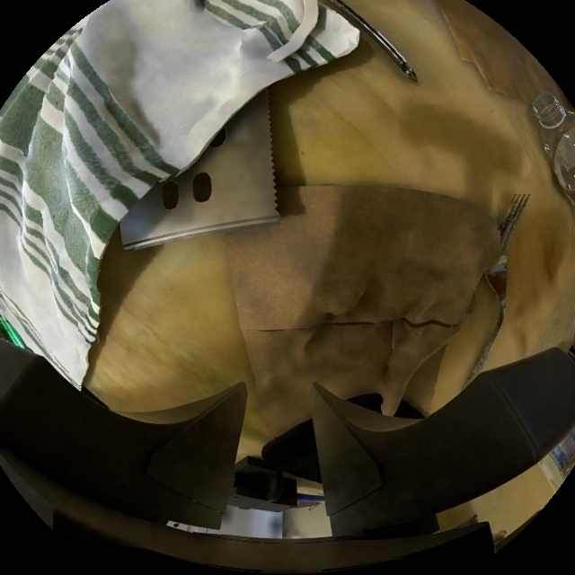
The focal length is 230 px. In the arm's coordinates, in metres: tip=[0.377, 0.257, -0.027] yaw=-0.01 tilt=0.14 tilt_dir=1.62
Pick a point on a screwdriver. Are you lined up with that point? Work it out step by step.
Screwdriver: at (396, 59)
Where the gripper would land: (280, 358)
Error right in the picture: about 0.064 m
Error up in the picture: about 0.185 m
Picture right, in the arm's axes = (cos(yaw), sin(yaw)) = (cos(-0.01), sin(-0.01)) = (1.000, -0.010)
Picture up, in the arm's axes = (-sin(yaw), cos(yaw)) = (0.010, 1.000)
Move = error right * picture right + error up * picture up = 0.064 * (1.000, -0.010) + 0.185 * (0.010, 1.000) = (0.066, 0.184) m
Target = tip + move = (0.377, 0.257) + (0.066, 0.184) = (0.443, 0.441) m
Length of the move = sqrt(0.066^2 + 0.184^2) = 0.195 m
Lined up (within 0.02 m)? 0.195 >= 0.02, so no
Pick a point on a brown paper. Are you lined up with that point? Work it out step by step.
Brown paper: at (385, 304)
Where the gripper would land: (280, 358)
Error right in the picture: about 0.064 m
Error up in the picture: about 0.038 m
Picture right, in the arm's axes = (cos(yaw), sin(yaw)) = (cos(-0.01), sin(-0.01)) = (1.000, -0.010)
Picture up, in the arm's axes = (-sin(yaw), cos(yaw)) = (0.010, 1.000)
Move = error right * picture right + error up * picture up = 0.064 * (1.000, -0.010) + 0.038 * (0.010, 1.000) = (0.064, 0.037) m
Target = tip + move = (0.377, 0.257) + (0.064, 0.037) = (0.441, 0.294) m
Length of the move = sqrt(0.064^2 + 0.037^2) = 0.074 m
Lined up (within 0.02 m)? 0.074 >= 0.02, so no
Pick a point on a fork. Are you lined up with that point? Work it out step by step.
Fork: at (498, 286)
Where the gripper would land: (280, 358)
Error right in the picture: about 0.159 m
Error up in the picture: about 0.052 m
Picture right, in the arm's axes = (cos(yaw), sin(yaw)) = (cos(-0.01), sin(-0.01)) = (1.000, -0.010)
Picture up, in the arm's axes = (-sin(yaw), cos(yaw)) = (0.010, 1.000)
Move = error right * picture right + error up * picture up = 0.159 * (1.000, -0.010) + 0.052 * (0.010, 1.000) = (0.160, 0.050) m
Target = tip + move = (0.377, 0.257) + (0.160, 0.050) = (0.537, 0.307) m
Length of the move = sqrt(0.160^2 + 0.050^2) = 0.168 m
Lined up (within 0.02 m)? 0.168 >= 0.02, so no
